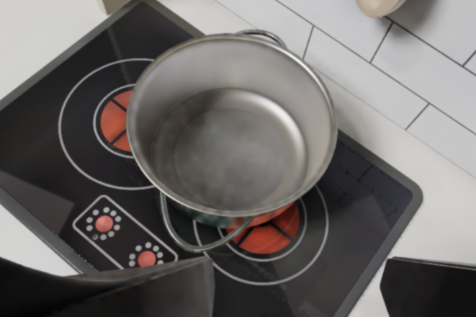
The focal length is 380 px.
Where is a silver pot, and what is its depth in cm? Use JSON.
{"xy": [214, 121], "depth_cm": 27.6}
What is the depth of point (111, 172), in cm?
25.7
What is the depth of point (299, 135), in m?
0.274
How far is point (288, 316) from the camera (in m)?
0.234
